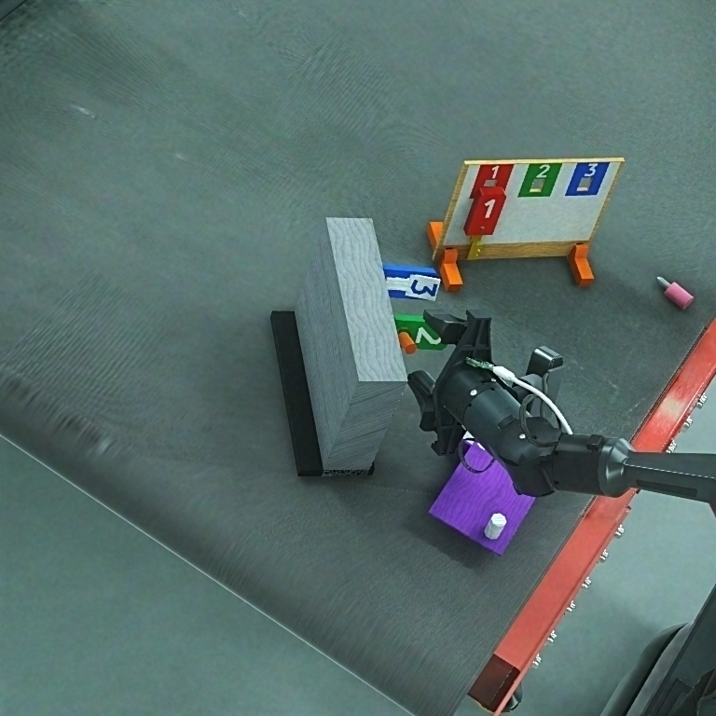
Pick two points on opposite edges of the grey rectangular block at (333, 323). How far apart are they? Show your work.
Real span ≈ 26.3 cm
Edge pixels: (319, 236), (360, 475)
Span in the image = √((360 - 319)² + (475 - 236)²) = 242 px
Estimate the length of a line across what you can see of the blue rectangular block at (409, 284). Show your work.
Real span ≈ 3.7 cm
Edge pixels: (409, 299), (411, 266)
Span in the image = √((411 - 409)² + (299 - 266)²) = 33 px
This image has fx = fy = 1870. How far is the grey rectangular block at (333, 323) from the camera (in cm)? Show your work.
Distance from the camera = focal length · real span / span in the image = 1870 · 26.3 / 242 = 203.2 cm
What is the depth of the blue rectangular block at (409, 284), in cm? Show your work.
Distance from the camera = focal length · real span / span in the image = 1870 · 3.7 / 33 = 209.7 cm
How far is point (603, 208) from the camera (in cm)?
225.3
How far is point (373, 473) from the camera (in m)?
2.050
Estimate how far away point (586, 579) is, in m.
2.050
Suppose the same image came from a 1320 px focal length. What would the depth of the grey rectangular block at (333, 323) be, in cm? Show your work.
Distance from the camera = focal length · real span / span in the image = 1320 · 26.3 / 242 = 143.5 cm
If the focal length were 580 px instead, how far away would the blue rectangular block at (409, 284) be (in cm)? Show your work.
Distance from the camera = focal length · real span / span in the image = 580 · 3.7 / 33 = 65.0 cm
